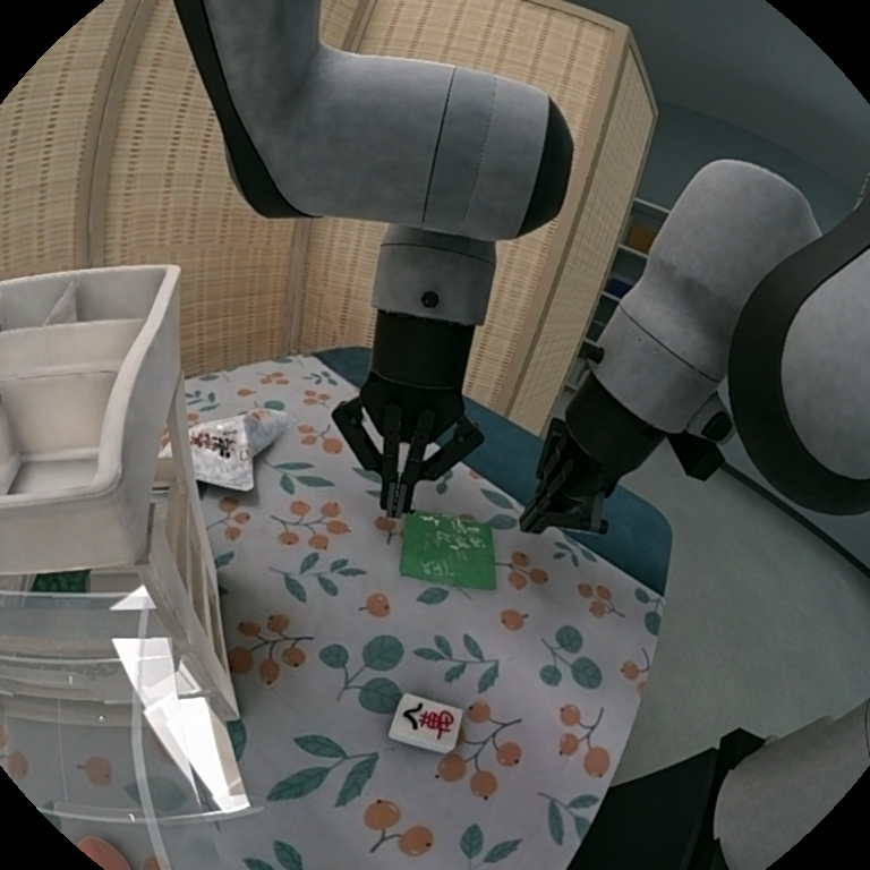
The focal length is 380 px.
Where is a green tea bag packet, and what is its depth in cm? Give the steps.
Location: (450, 549)
Opposite edges: (403, 542), (494, 558)
Size in the image = sqrt((494 - 403)^2 + (558 - 542)^2) = 92 px
True size: about 9.5 cm
Distance = focal length * true size / size in the image = 380 * 9.5 / 92 = 39.2 cm
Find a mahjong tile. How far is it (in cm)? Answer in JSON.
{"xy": [434, 723], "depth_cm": 19.9}
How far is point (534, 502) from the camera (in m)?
0.333
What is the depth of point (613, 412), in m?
0.224
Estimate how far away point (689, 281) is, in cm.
16.0
